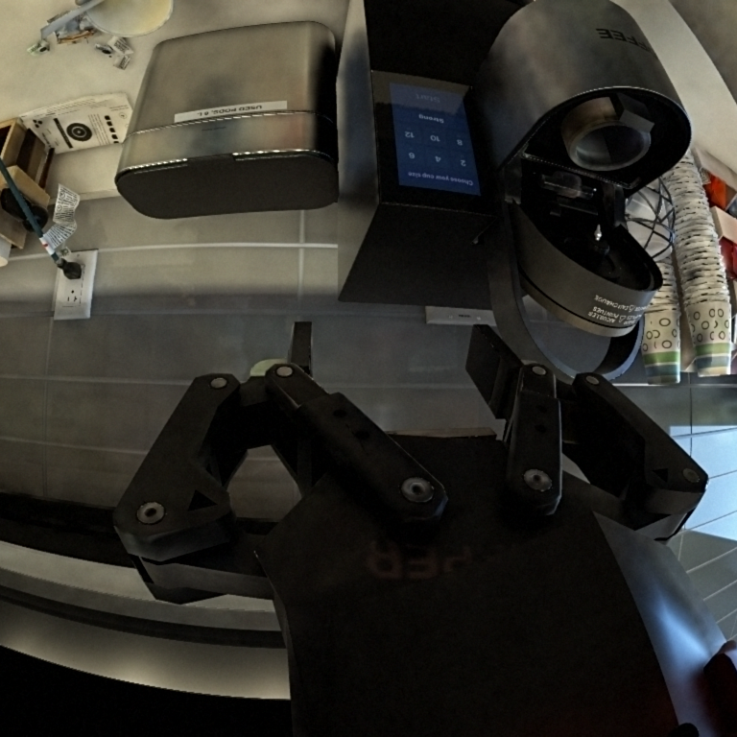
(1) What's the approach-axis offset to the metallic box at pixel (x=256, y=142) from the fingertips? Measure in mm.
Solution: approx. 259 millimetres
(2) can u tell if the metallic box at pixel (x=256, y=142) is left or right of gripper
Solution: left
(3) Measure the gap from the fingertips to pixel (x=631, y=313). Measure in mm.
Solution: approx. 164 millimetres
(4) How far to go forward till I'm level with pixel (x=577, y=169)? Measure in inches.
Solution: approx. 4 inches
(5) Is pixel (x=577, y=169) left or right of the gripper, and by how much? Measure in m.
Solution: 0.15 metres to the right
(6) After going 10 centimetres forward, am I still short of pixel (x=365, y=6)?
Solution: yes
